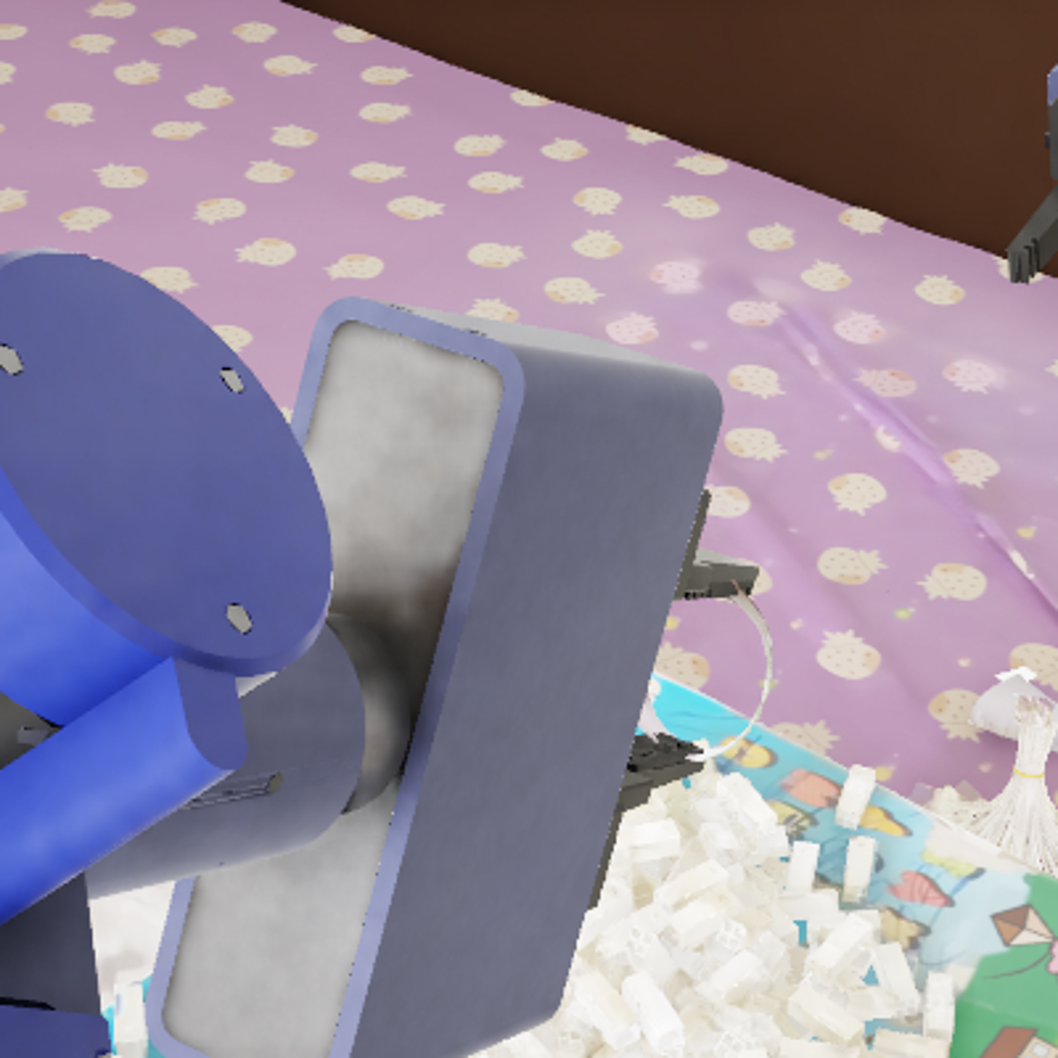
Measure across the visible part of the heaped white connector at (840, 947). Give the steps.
Real span ≈ 2.5 cm
Edge pixels: (820, 970), (866, 920)
Span in pixels = √((866 - 820)² + (970 - 920)²) = 68 px
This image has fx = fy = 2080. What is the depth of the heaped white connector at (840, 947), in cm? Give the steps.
Distance = focal length × real span / span in pixels = 2080 × 2.5 / 68 = 76.5 cm
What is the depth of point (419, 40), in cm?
204.0
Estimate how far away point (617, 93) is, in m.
1.940
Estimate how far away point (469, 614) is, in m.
0.370
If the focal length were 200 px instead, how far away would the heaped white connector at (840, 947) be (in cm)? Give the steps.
Distance = focal length × real span / span in pixels = 200 × 2.5 / 68 = 7.4 cm
